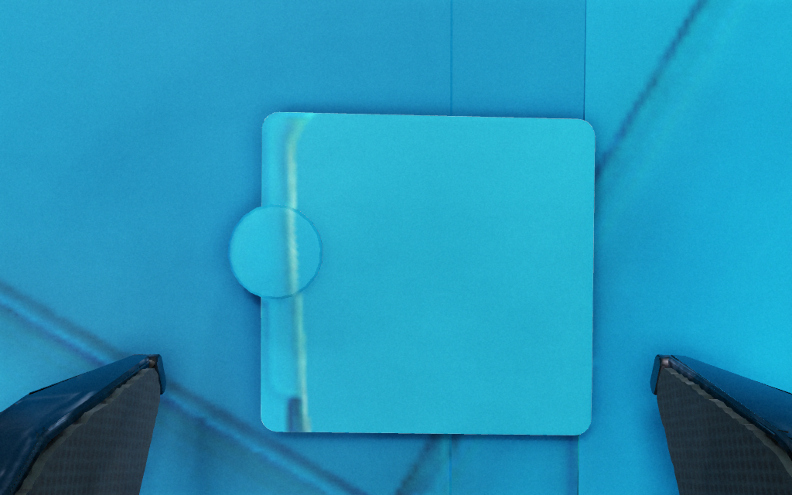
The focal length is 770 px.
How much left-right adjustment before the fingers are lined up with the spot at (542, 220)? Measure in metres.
Right 0.020 meters.

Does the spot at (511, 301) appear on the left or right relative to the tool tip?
Right.

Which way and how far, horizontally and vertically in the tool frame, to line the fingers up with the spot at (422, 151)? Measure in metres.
Right 0.002 meters, up 0.022 meters.

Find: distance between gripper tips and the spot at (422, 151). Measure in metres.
0.031 meters.

